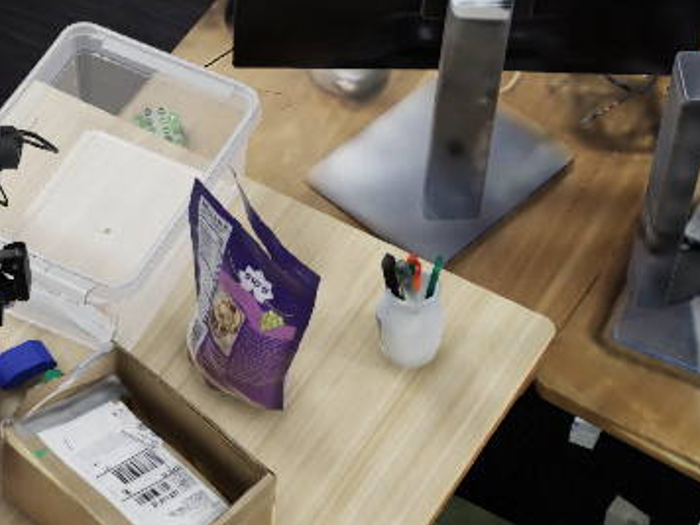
Now determine: the spot at pixel x=89, y=461 or the spot at pixel x=317, y=152, which is farther from the camera?
[A] the spot at pixel x=89, y=461
[B] the spot at pixel x=317, y=152
Answer: [B]
Now determine: the cardboard box at pixel x=79, y=474 or the spot at pixel x=604, y=193, which is farther from the camera?
[A] the cardboard box at pixel x=79, y=474
[B] the spot at pixel x=604, y=193
Answer: [B]
Need depth of the spot at pixel x=376, y=301 from the camera.
[A] 295 centimetres
[B] 513 centimetres
Answer: [A]
Any idea how far the spot at pixel x=604, y=193 is from the spot at pixel x=376, y=301?
[A] 85 centimetres
[B] 41 centimetres
[C] 176 centimetres
[D] 20 centimetres
Answer: [B]
Where along the depth axis is the spot at pixel x=484, y=411, counting from the camera?
[A] 568 centimetres
[B] 287 centimetres
Answer: [B]
Estimate how far the spot at pixel x=317, y=152 lies from the spot at pixel x=89, y=461 in the physical scene.
[A] 68 centimetres
[B] 145 centimetres
Answer: [A]
camera to the spot at pixel x=549, y=337 distance pls
[A] 615 centimetres
[B] 293 centimetres
[C] 140 centimetres
[D] 67 centimetres
Answer: [B]
Work out how far the spot at pixel x=315, y=431 is from the camera's viewpoint.
[A] 151 centimetres
[B] 81 centimetres
[C] 284 centimetres
[D] 43 centimetres
Answer: [C]
